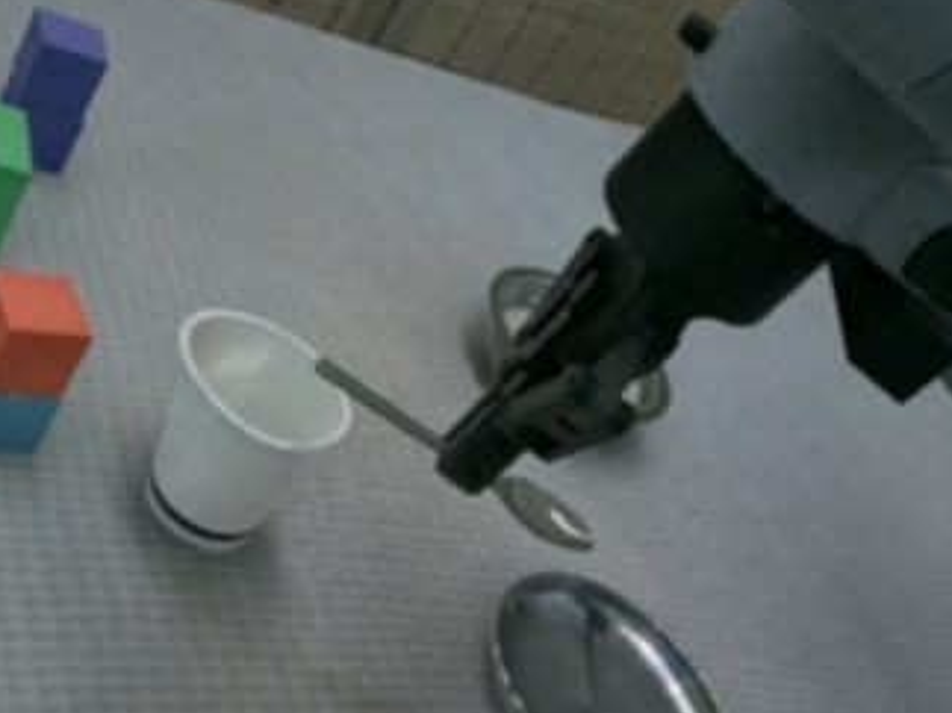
The silver plate @ (596, 673) — depth in centimeters?
68.9 centimetres.
What width must the gripper clear to close on the white cup @ (260, 443) in centimeters?
6.5 centimetres.
The white cup @ (260, 443) length in centimeters?
9.8 centimetres.
Report the depth value at the spoon @ (529, 511). (Unit: centimeters)
56.5 centimetres.
Between the purple block @ (75, 51) and the white cup @ (260, 443), which is further from where the shot was taken?
The purple block.
